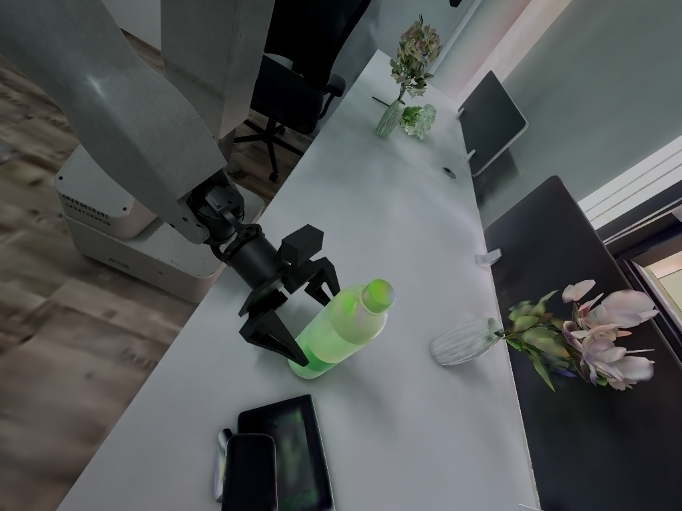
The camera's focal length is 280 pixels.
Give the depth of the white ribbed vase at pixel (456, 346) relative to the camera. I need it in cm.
around 47.4 centimetres

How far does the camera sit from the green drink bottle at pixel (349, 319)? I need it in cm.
around 27.5 centimetres

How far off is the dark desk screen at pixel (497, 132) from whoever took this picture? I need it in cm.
around 111.9 centimetres

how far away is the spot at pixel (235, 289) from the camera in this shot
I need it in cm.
around 42.8 centimetres

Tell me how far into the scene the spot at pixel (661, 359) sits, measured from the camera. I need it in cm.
around 37.7 centimetres

